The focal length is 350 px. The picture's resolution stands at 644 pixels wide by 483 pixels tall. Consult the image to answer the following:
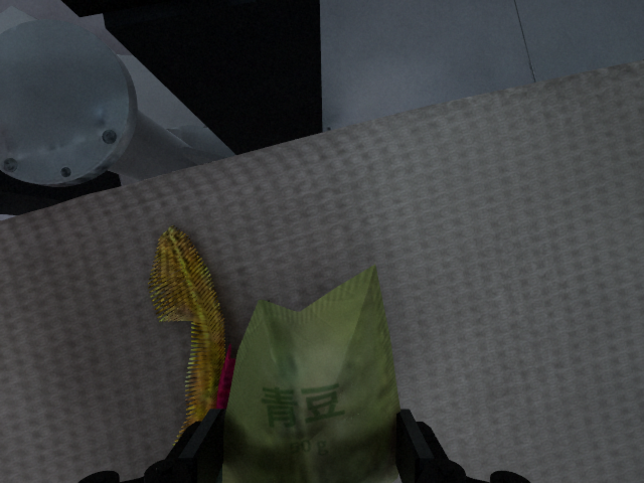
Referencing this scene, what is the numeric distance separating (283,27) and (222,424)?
0.848ft

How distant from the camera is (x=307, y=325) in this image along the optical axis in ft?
0.46

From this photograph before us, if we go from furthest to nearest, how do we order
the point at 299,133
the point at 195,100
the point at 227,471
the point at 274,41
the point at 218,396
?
the point at 299,133 > the point at 195,100 > the point at 274,41 > the point at 218,396 > the point at 227,471

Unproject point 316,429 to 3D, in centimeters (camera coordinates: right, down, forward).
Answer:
(-0.2, 6.8, 12.9)

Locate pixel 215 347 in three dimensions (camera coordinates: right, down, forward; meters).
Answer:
(-0.065, 0.065, 0.216)

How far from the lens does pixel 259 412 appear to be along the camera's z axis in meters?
0.13

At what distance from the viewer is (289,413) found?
0.13 meters

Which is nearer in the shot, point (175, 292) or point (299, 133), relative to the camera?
point (175, 292)

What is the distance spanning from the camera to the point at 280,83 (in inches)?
13.57

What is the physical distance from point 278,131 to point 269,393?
412mm

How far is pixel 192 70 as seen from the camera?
0.30 m

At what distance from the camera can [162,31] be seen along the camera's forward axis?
0.24m

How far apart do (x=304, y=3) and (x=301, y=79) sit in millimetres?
110

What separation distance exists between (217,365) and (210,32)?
227mm

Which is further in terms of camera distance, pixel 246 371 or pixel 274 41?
pixel 274 41

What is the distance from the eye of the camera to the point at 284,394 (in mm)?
129

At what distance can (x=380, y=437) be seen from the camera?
0.461 feet
